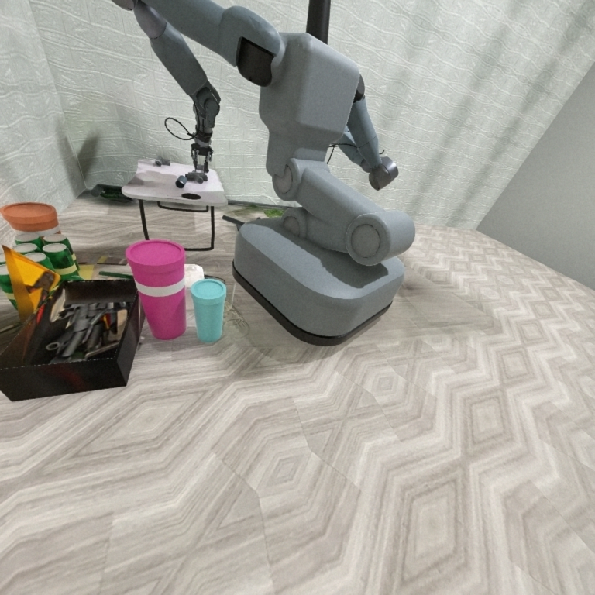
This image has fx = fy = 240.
- How far away does the pink tumbler near (x=169, y=313) sit from the point where this was shot, in centimetres? Return JSON.
- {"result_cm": 67.2}
- What's the depth of the spot at pixel (x=321, y=112) in this frame, in centimetres? Return JSON.
- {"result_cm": 75.8}
- Between the teal tumbler near (x=204, y=314) and the spot at pixel (x=329, y=138), how far is it, in centimetres? Return JSON.
- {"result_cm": 75.7}
- I need to know which of the black toolbox near (x=53, y=351) and the spot at pixel (x=213, y=225) is farther from the camera. Return JSON.
- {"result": "spot at pixel (x=213, y=225)"}
- Looking at this photo, what's the depth of the teal tumbler near (x=204, y=314), in centimetres? Return JSON.
- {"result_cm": 67.8}
- What's the camera depth reading for the spot at pixel (x=15, y=398), in centimetres? Return JSON.
- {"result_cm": 52.1}
